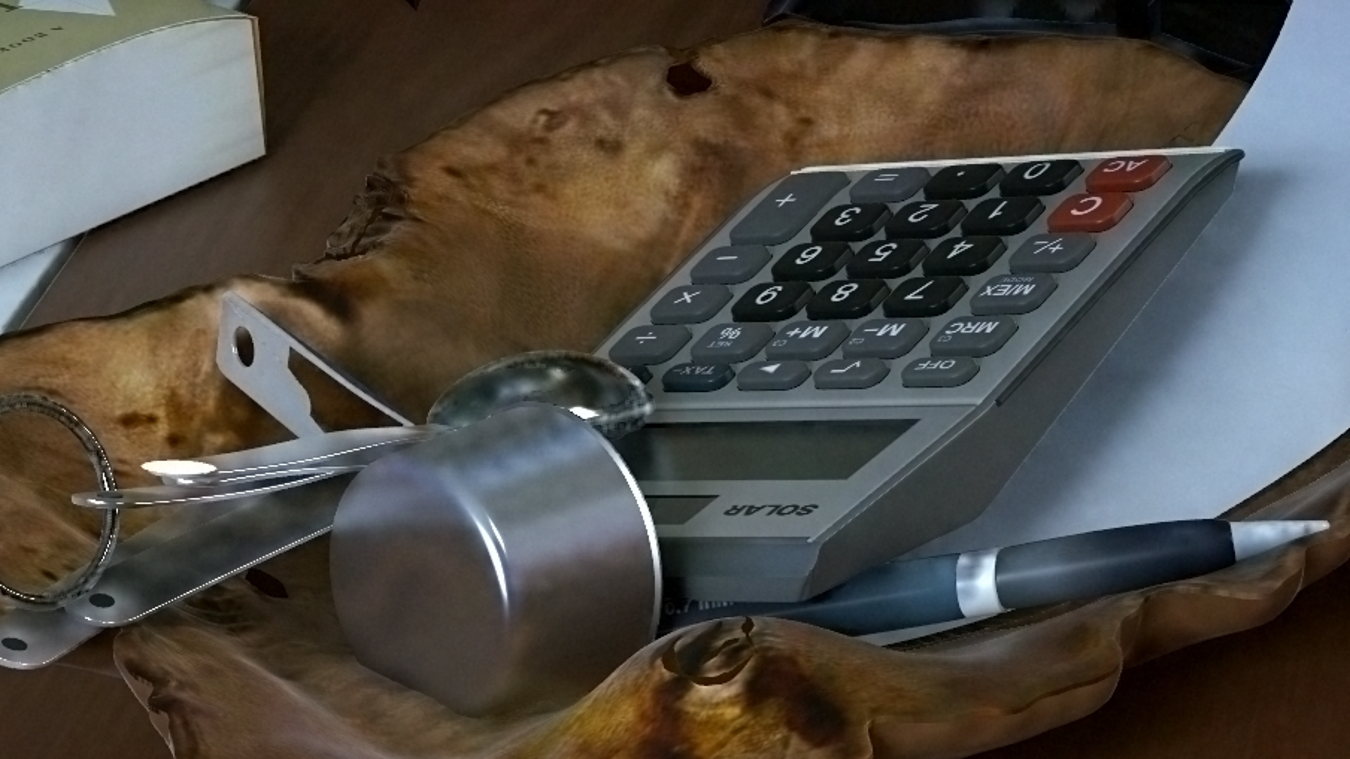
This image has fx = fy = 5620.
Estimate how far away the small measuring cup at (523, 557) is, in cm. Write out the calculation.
Actual span ≈ 5.5 cm
Opposite edges: (343, 632), (647, 507)
Span in the image = √((647 - 343)² + (632 - 507)²) = 329 px
Distance = focal length · actual span / span in the image = 5620 · 5.5 / 329 = 94.0 cm
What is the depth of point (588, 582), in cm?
90.4
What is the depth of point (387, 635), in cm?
91.8
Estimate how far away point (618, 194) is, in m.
1.061
